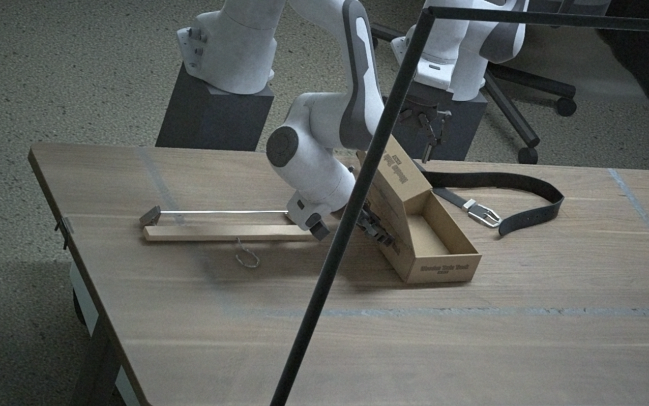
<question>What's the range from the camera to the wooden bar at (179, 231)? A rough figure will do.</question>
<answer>4.3 m</answer>
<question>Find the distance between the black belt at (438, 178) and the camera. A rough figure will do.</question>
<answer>4.8 m</answer>
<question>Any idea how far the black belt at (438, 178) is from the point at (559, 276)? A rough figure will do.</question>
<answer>0.3 m</answer>
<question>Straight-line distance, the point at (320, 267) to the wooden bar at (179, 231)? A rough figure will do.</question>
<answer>0.3 m</answer>
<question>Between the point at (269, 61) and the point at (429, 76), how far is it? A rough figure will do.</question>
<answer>0.5 m</answer>
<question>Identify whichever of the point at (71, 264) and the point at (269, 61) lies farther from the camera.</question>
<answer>the point at (71, 264)</answer>
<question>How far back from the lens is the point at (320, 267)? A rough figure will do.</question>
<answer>4.4 m</answer>
